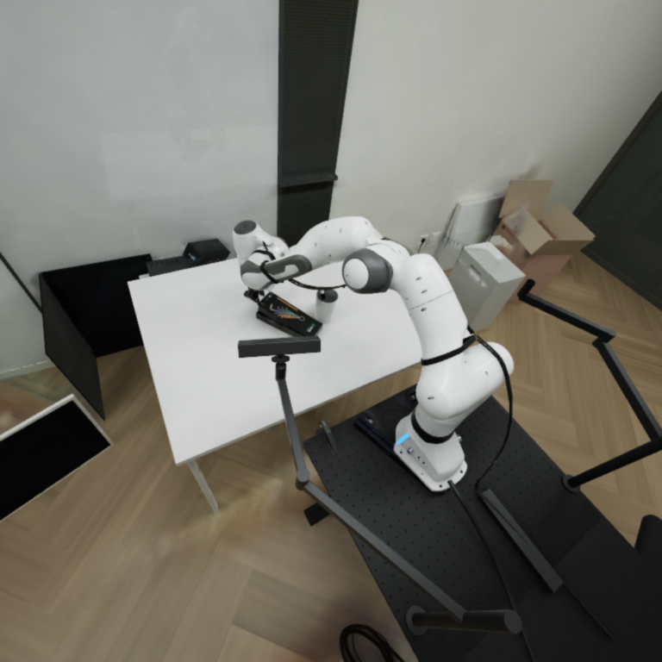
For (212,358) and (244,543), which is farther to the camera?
(244,543)

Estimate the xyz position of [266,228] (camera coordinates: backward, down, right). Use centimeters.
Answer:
(-189.4, -55.0, -34.6)

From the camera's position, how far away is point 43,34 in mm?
1034

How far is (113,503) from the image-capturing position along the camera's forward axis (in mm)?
1551

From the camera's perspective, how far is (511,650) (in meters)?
0.807

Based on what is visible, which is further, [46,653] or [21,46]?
[46,653]

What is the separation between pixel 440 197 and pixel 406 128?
63.6 cm

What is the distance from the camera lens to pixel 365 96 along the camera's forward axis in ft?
5.271

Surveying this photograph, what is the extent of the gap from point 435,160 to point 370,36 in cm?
81.9

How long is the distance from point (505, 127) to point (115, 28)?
2.044m

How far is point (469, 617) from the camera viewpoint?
570 mm

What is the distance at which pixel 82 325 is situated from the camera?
1.790 meters

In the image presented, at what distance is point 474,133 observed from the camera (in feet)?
6.768

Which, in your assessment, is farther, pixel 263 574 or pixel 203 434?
pixel 263 574

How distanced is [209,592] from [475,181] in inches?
106.35

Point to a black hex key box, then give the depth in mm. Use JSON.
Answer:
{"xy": [300, 320], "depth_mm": 1337}

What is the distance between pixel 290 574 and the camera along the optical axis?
1469mm

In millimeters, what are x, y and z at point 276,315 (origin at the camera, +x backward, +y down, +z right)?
(-1317, -60, -205)
